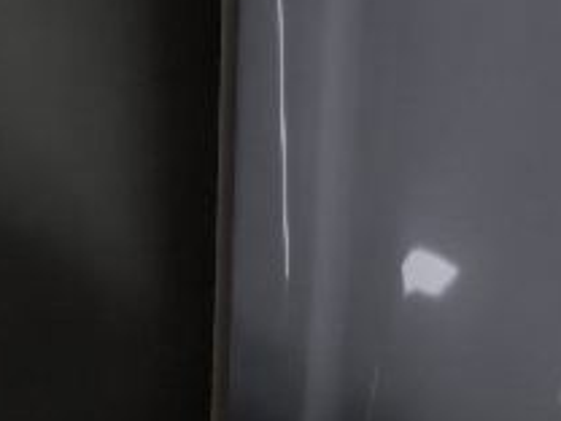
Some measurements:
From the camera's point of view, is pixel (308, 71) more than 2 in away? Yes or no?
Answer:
yes
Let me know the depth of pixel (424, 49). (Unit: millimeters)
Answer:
112 mm
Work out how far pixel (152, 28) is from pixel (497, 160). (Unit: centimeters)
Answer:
3.6 cm
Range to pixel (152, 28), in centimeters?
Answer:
11.6 cm
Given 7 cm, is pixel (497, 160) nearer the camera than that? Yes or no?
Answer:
no
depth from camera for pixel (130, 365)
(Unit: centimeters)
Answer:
12.7 cm
